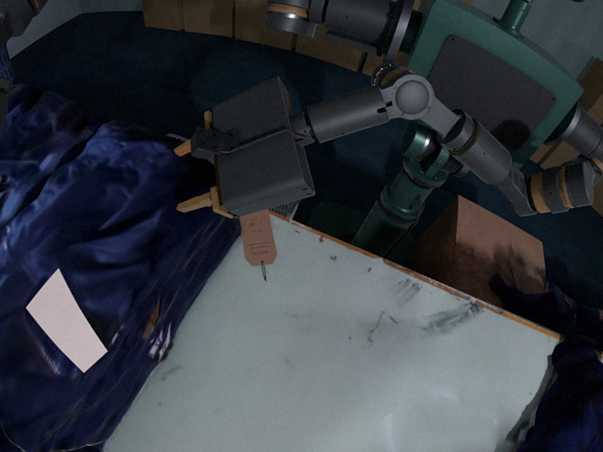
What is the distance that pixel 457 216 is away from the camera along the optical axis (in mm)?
983

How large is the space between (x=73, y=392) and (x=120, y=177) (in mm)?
288

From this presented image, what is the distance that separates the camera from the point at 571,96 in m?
0.31

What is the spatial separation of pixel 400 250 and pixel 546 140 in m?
0.85

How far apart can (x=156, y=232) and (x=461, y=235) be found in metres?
0.98

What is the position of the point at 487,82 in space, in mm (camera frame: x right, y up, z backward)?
(315, 243, -373)

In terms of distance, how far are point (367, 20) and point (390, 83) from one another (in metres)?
0.24

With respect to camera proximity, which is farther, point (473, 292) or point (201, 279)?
point (473, 292)

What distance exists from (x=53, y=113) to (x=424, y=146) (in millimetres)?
792

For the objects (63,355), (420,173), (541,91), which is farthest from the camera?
(420,173)

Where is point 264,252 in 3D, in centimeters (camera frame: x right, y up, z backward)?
(-6.9, -4.8, -52.7)

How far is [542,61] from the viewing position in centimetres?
29.6

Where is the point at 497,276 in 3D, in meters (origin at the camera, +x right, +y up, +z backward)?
(0.714, -0.184, -0.867)

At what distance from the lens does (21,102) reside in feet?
1.30

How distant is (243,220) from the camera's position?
1.819ft

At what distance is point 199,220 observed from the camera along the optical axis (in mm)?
350

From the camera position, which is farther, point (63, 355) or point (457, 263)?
point (457, 263)

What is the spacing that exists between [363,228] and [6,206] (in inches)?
37.55

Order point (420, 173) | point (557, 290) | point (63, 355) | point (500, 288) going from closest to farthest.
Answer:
point (63, 355) < point (420, 173) < point (500, 288) < point (557, 290)

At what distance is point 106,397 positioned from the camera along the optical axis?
292mm

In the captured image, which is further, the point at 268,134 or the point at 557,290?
the point at 557,290

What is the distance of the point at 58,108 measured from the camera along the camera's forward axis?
39.9 cm

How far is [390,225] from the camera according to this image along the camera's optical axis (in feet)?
2.67
